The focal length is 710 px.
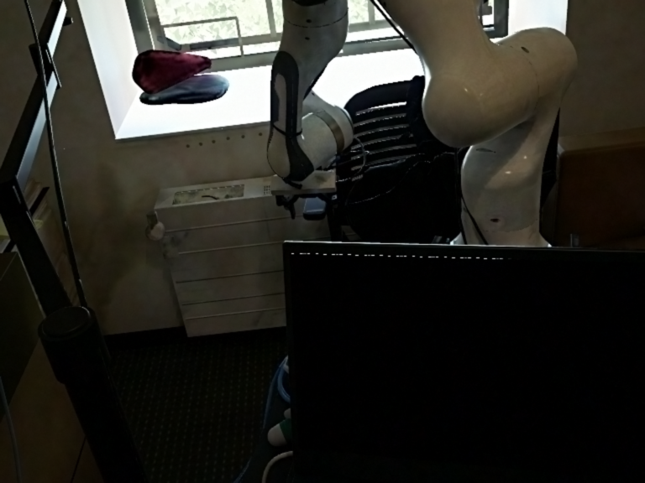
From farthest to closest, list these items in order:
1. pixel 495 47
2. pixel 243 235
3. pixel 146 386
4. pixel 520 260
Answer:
pixel 146 386 → pixel 243 235 → pixel 495 47 → pixel 520 260

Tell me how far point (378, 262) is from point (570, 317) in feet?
0.608

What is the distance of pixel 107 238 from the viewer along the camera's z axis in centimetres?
208.0

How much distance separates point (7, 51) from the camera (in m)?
1.787

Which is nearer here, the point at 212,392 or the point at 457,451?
the point at 457,451

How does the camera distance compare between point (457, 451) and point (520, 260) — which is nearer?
point (520, 260)

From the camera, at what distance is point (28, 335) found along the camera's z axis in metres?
1.368

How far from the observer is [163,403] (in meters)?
2.061

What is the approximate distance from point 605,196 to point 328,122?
854mm

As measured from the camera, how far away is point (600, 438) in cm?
67.6

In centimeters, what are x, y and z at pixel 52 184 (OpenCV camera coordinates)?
(-75.4, -16.1, 198.1)

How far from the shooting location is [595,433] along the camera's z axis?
676 millimetres

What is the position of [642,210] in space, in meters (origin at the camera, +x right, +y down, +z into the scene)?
(0.823, -0.079, 1.828)

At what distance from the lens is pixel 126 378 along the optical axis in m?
2.173

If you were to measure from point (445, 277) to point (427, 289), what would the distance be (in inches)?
0.87

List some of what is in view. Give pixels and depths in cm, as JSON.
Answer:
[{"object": "black chair", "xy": [392, 88], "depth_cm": 172.3}]

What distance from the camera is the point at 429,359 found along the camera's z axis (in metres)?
0.699

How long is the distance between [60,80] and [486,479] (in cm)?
154.5
